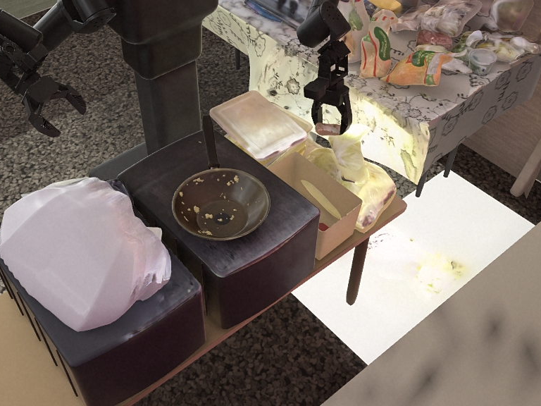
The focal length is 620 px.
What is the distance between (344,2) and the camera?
210.0cm

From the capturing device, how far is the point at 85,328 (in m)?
1.35

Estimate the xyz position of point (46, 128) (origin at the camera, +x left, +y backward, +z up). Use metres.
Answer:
(0.543, -1.491, 0.181)

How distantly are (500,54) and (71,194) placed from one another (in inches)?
61.27

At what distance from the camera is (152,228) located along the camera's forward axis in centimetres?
158.6

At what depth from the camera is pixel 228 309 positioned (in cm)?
160.9

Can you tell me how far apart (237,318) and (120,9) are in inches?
34.90

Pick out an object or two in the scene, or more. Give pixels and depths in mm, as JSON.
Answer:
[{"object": "dark frying pan", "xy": [200, 208], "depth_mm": 1646}]

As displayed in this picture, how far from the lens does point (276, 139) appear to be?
197.6 centimetres

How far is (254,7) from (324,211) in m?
0.95

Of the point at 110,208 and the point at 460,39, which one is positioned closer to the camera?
the point at 110,208

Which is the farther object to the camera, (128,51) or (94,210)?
(128,51)

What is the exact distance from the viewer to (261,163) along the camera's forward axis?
2.02 meters

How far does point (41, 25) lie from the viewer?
5.573ft

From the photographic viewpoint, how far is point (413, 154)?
2100 millimetres

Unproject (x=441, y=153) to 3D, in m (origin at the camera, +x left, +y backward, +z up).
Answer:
(-0.604, -2.241, 0.176)

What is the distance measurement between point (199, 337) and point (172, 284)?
0.20 metres

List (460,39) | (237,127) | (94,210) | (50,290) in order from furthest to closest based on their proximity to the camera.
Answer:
(460,39), (237,127), (94,210), (50,290)
